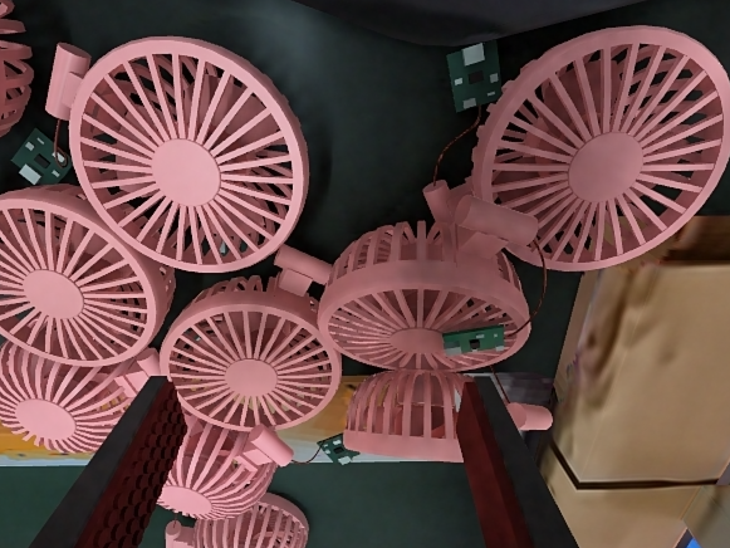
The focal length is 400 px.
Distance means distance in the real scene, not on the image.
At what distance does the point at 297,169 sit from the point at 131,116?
0.251 feet

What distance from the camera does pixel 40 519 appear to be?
1.145 ft

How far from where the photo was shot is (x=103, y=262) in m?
0.193

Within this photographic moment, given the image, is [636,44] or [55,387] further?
[55,387]

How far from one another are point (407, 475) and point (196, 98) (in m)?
0.298

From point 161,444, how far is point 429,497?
0.933ft

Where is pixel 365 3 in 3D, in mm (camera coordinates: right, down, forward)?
(0, -106, 158)

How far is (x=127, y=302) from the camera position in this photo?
0.759 ft

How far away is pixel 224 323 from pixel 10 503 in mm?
318

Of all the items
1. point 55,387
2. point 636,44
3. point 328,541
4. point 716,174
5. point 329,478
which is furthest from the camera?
point 328,541

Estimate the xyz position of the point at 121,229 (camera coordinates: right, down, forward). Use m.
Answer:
(-0.104, -0.019, 0.169)

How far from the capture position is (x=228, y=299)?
0.609 feet

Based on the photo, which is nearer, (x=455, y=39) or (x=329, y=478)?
(x=455, y=39)

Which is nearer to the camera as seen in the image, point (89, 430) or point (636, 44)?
point (636, 44)

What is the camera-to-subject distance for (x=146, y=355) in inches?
8.89

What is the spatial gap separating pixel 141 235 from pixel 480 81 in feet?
0.529

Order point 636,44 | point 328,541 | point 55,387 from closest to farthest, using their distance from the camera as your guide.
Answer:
point 636,44 < point 55,387 < point 328,541

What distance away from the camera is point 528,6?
15.8 cm

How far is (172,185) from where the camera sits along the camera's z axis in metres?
0.157

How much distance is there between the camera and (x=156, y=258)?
176 millimetres

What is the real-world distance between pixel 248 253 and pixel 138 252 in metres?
0.048

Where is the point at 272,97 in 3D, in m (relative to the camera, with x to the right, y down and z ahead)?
(-0.033, -0.063, 0.144)

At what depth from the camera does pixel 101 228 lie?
0.167 m
